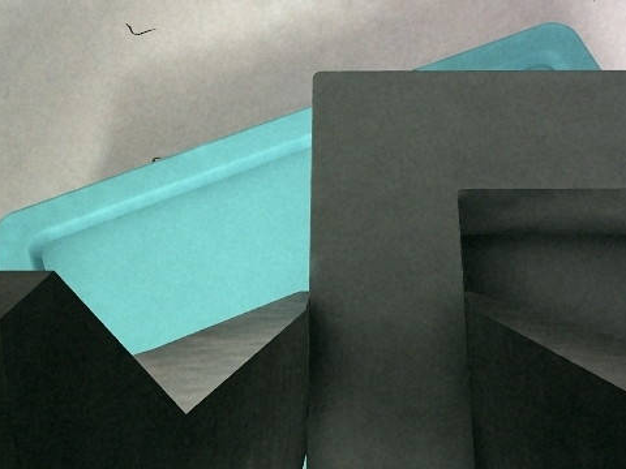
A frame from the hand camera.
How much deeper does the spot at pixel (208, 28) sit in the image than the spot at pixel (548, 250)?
The spot at pixel (208, 28) is farther by 33.1 cm.

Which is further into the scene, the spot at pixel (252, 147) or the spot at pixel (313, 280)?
the spot at pixel (252, 147)

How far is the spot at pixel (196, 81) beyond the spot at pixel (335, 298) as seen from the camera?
I'd say 33.5 cm.

